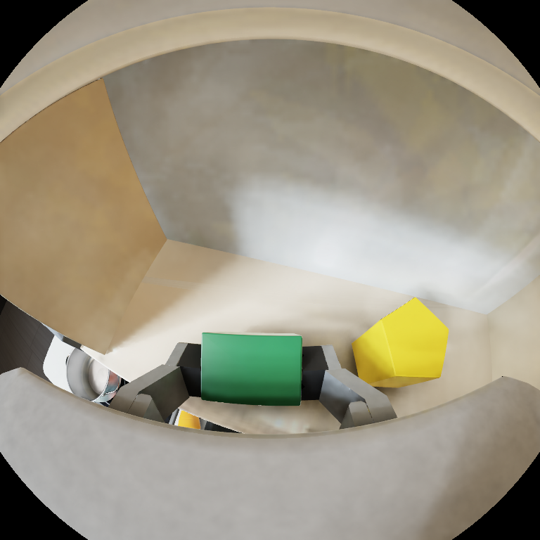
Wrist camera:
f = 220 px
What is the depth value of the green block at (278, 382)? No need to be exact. 0.07 m.
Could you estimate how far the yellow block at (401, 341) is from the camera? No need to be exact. 0.08 m.
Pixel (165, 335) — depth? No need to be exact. 0.12 m.
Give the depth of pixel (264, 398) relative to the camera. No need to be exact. 0.07 m.
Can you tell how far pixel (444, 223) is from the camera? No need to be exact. 0.08 m.
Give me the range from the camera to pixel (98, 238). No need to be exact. 0.09 m.
